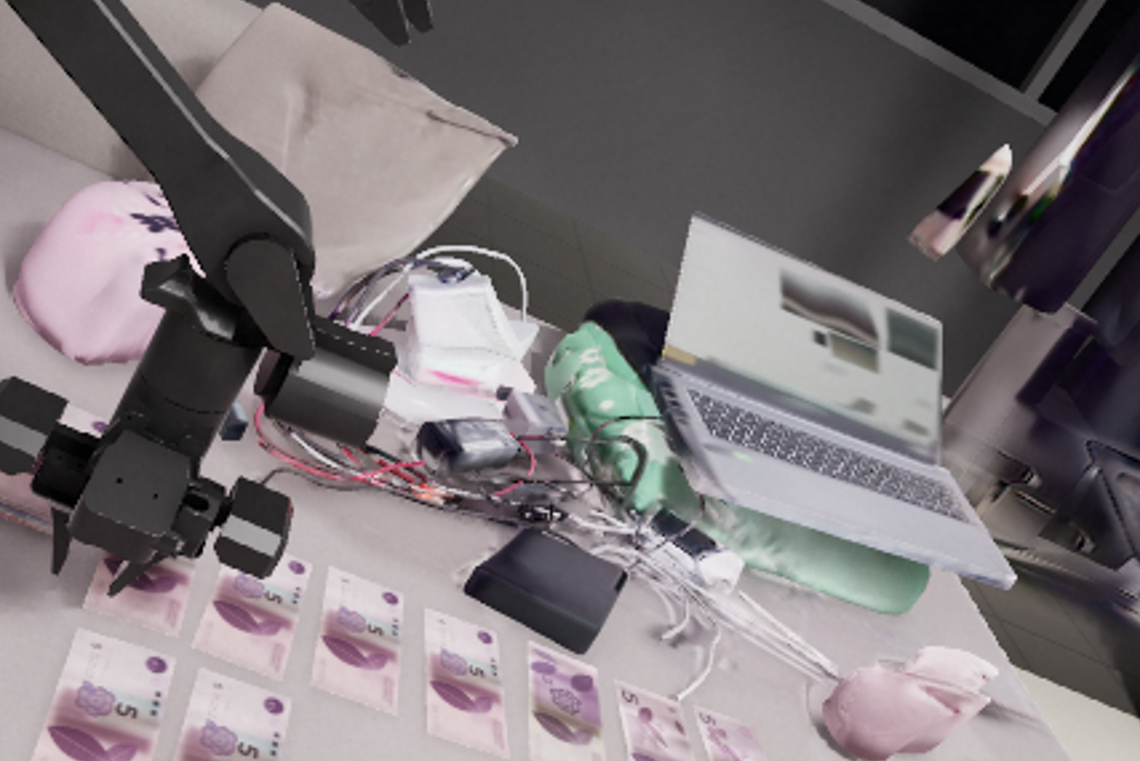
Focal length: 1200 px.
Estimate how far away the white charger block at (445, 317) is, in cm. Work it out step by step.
Actual size ≈ 9.6 cm
Opposite edges: (413, 317), (503, 317)
Size in the image = 503 − 413 = 90 px
Distance = focal length × actual size ÷ size in the image = 1200 × 9.6 ÷ 90 = 128.0 cm
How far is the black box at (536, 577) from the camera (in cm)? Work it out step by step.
Actual size ≈ 10.7 cm
Opposite edges: (494, 555), (608, 615)
Size in the image = √((608 − 494)² + (615 − 555)²) = 129 px
Distance = focal length × actual size ÷ size in the image = 1200 × 10.7 ÷ 129 = 99.5 cm
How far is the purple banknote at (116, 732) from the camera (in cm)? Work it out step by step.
Actual size ≈ 6.3 cm
Opposite edges: (48, 712), (155, 744)
Size in the image = √((155 − 48)² + (744 − 712)²) = 112 px
Distance = focal length × actual size ÷ size in the image = 1200 × 6.3 ÷ 112 = 67.5 cm
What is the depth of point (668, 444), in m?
1.252
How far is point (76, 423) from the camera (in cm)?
90.0
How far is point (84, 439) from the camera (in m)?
0.689
